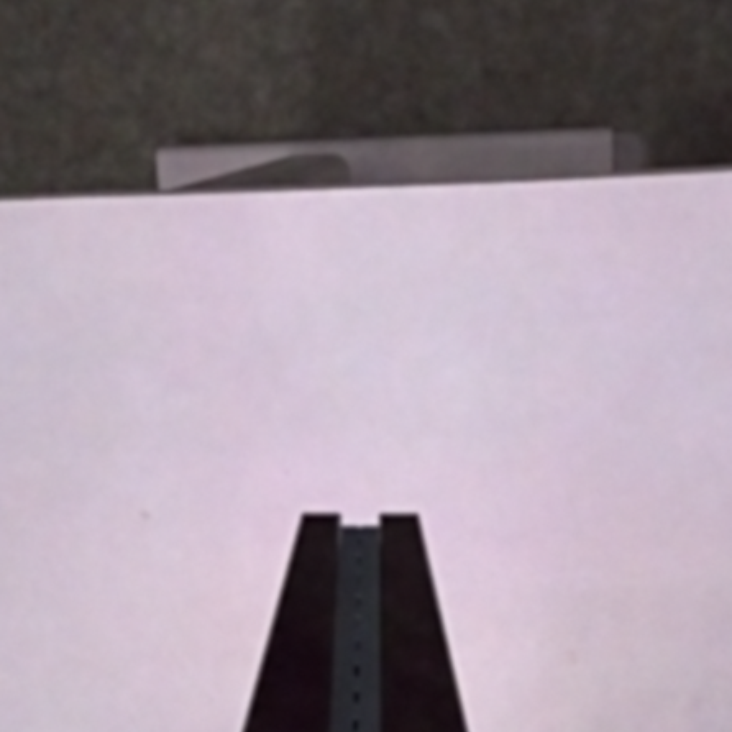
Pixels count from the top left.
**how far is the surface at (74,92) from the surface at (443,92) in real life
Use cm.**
33.7

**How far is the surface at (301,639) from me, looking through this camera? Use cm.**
13.6

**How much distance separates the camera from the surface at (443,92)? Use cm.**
114.1

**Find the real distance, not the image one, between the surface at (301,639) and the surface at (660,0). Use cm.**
103.6

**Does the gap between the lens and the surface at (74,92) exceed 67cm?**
Yes.

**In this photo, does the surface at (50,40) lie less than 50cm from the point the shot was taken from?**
No.

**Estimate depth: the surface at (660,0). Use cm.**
108.8

